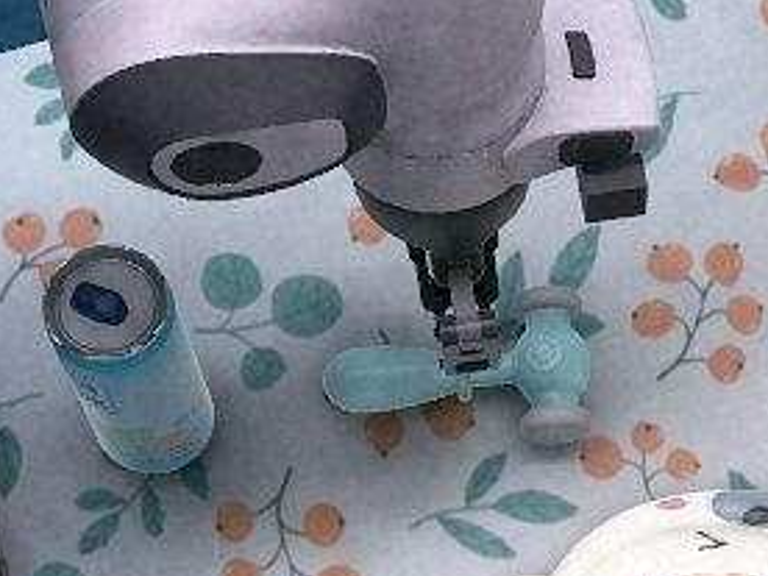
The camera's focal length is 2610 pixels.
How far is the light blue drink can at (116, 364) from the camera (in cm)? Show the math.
Actual span ≈ 5.4 cm
Edges: (72, 385), (186, 333)
Apparent span = √((186 − 72)² + (385 − 333)²) = 125 px
Depth = focal length × actual span / apparent span = 2610 × 5.4 / 125 = 112.8 cm
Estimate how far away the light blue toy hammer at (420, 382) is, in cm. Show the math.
Actual span ≈ 12.6 cm
Edges: (328, 396), (589, 359)
Apparent span = √((589 − 328)² + (396 − 359)²) = 264 px
Depth = focal length × actual span / apparent span = 2610 × 12.6 / 264 = 124.6 cm
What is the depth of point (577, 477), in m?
1.26
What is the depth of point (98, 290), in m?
1.13
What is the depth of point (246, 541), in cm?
124.2
